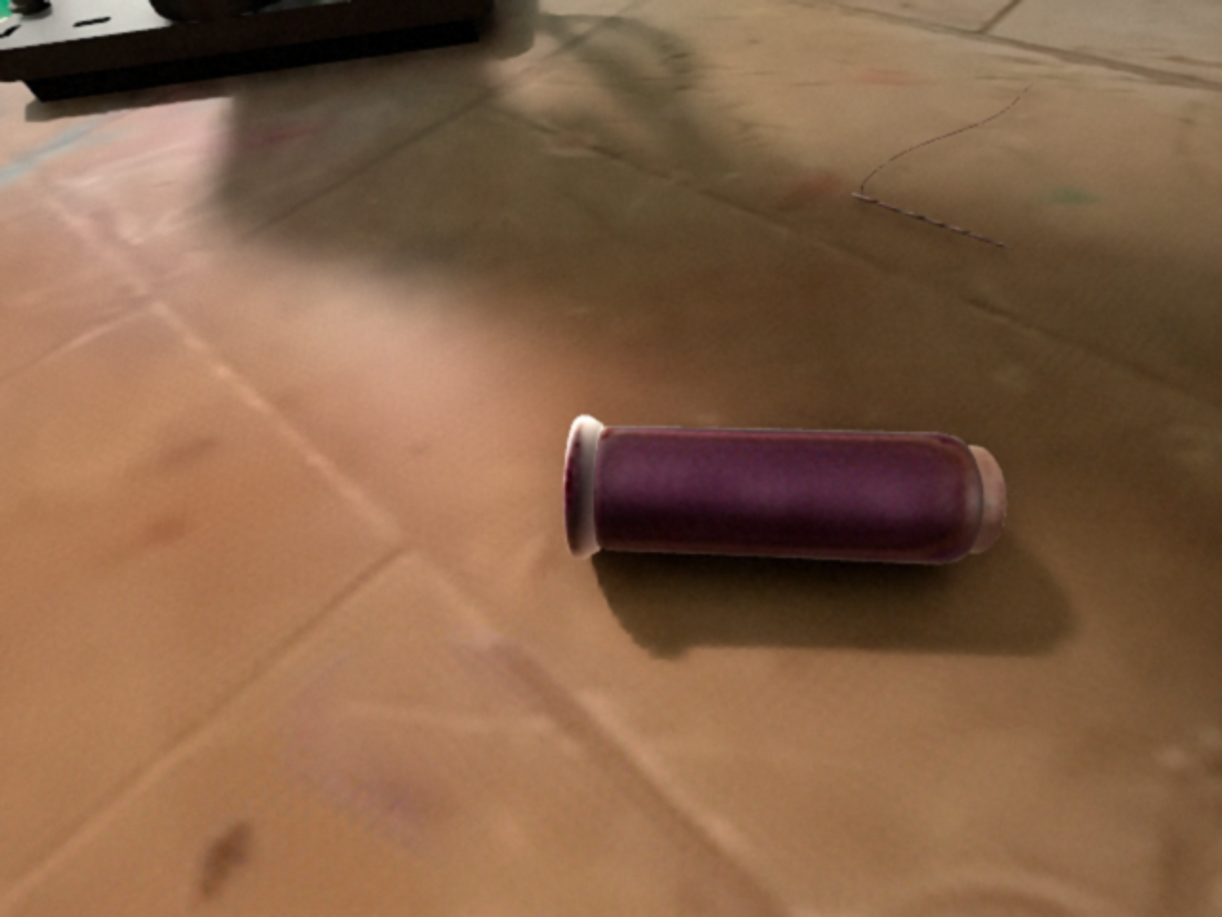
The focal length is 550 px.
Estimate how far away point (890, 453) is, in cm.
7.8
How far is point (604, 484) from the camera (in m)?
0.08
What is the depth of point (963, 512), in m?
0.07
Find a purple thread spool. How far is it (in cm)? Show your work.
Pixel: (938, 520)
Opposite edges: (563, 487), (1006, 493)
Span in pixels = sqrt((1006 - 563)**2 + (493 - 487)**2) = 443 px
True span ~ 6.1 cm
Distance from the camera = focal length * true span / span in pixels = 550 * 6.1 / 443 = 7.6 cm
